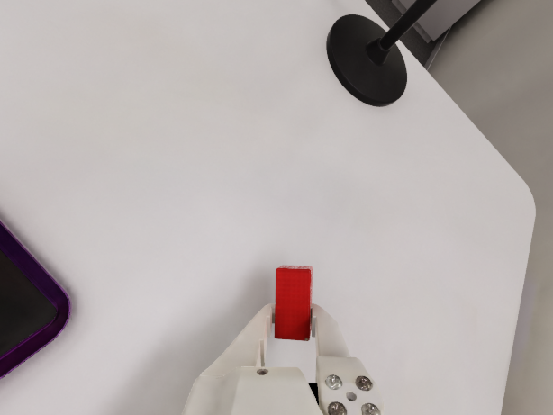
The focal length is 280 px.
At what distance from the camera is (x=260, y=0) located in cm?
28.3

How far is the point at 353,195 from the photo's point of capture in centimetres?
26.9

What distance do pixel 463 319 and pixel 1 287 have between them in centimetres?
38.8

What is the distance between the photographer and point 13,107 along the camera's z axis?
0.601ft

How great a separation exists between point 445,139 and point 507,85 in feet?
2.211

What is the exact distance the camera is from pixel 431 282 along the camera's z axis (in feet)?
0.925

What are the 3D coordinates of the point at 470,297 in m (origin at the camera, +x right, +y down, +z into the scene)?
(0.224, 0.104, 0.299)

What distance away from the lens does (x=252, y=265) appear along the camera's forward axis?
215mm

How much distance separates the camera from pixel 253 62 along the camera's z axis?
0.857ft

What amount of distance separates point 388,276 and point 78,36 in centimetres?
31.7

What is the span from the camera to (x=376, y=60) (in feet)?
0.987

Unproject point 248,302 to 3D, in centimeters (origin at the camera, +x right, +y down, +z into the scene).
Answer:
(-2.1, 7.3, 20.6)

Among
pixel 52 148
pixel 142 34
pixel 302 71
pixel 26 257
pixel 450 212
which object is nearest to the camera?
pixel 26 257

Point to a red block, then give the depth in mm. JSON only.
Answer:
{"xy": [290, 326], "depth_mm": 153}

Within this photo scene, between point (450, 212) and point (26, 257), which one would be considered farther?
point (450, 212)

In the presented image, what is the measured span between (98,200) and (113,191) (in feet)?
0.033

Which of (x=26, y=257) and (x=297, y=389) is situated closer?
(x=297, y=389)

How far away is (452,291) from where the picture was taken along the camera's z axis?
0.291m
